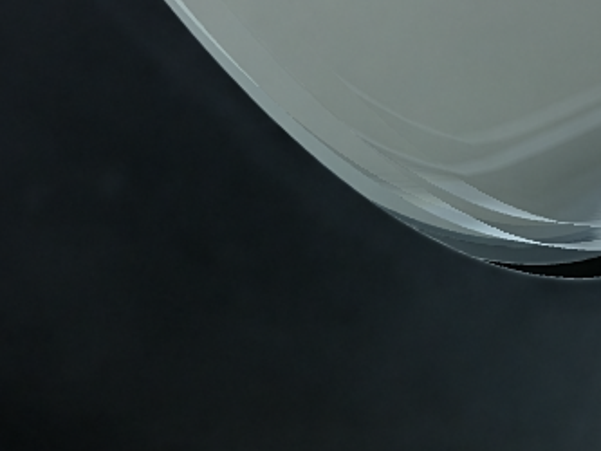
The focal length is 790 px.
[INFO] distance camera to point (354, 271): 12.3 cm.
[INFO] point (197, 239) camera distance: 10.8 cm.
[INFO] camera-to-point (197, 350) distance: 10.9 cm.
